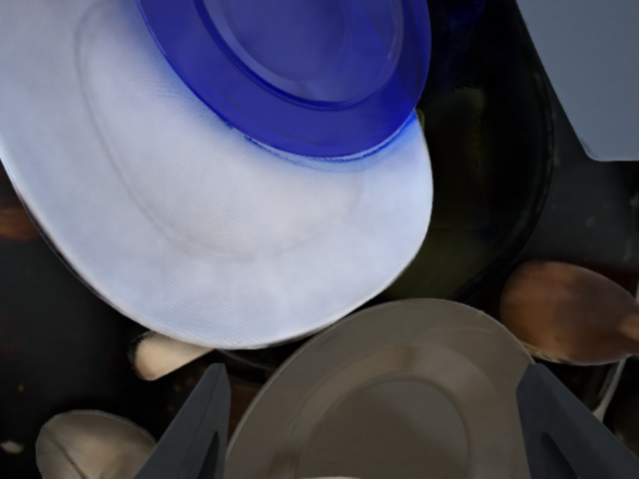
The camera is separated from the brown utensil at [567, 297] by 262 millimeters.
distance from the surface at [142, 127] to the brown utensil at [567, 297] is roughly 247 millimeters
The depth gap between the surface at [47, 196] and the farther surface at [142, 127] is 49 millimeters.
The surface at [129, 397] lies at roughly 222 millimeters from the camera.
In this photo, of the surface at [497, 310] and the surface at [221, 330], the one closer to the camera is the surface at [221, 330].
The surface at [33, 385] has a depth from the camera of 208 millimeters.
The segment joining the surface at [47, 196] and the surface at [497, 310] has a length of 258 millimeters.
